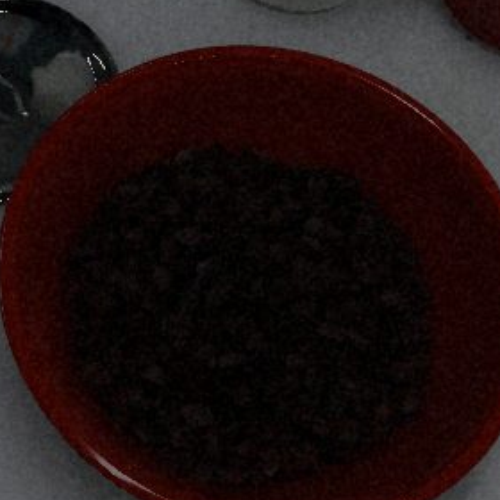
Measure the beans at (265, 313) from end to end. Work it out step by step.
True size ≈ 12.0 cm
Edge pixels: (69, 324), (424, 305)
Apparent size = sqrt((424 - 69)^2 + (324 - 305)^2) = 356 px
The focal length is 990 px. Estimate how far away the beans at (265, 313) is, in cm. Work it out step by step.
Depth = focal length * true size / apparent size = 990 * 12.0 / 356 = 33.4 cm
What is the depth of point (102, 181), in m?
0.33
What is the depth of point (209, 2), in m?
0.42
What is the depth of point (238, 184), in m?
0.34
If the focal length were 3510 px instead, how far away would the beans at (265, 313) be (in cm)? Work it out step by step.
Depth = focal length * true size / apparent size = 3510 * 12.0 / 356 = 118.3 cm
